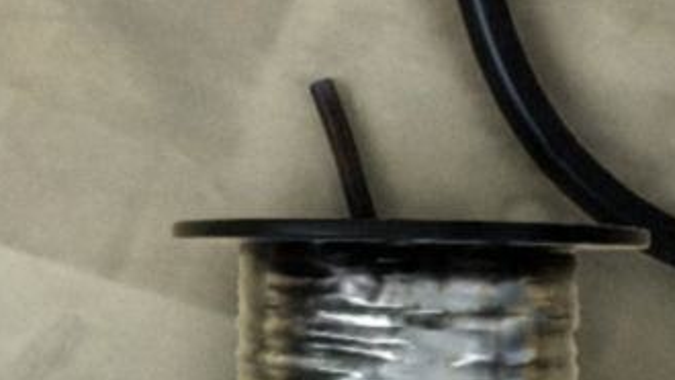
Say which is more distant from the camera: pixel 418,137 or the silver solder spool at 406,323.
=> Pixel 418,137 is further away.
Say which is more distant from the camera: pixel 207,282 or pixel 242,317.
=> Pixel 207,282 is further away.
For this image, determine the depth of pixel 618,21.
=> I'd estimate 18.5cm.
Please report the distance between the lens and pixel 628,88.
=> I'd estimate 18.4cm.
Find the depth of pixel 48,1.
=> Around 18.4cm.
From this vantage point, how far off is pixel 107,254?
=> That's 18.2cm.
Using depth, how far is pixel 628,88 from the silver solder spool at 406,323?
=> Around 6.5cm.
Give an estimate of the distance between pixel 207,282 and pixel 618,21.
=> It comes to 6.8cm.
